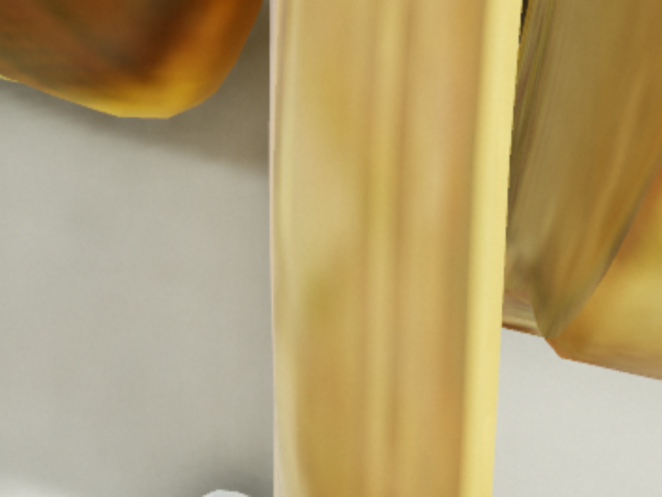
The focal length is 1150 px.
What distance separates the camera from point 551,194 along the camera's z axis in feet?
0.35

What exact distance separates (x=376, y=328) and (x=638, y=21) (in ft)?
0.15

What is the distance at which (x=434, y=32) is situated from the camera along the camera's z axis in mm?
45

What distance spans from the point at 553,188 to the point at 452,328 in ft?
0.20

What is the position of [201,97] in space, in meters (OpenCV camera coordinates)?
(-0.010, -0.012, 0.090)

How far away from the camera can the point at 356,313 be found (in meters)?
0.05

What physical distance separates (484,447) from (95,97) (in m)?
0.05

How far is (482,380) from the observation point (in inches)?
1.84

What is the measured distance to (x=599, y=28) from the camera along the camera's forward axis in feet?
0.33

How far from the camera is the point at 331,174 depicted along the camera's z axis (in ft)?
0.16

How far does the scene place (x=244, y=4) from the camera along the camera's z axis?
0.08 meters

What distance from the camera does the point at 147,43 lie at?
83mm

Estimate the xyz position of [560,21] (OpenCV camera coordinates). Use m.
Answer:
(0.023, -0.023, 0.118)

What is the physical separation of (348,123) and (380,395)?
0.01m

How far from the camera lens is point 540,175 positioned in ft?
0.38

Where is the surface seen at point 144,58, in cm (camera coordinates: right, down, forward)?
(-1.4, -1.4, 8.4)
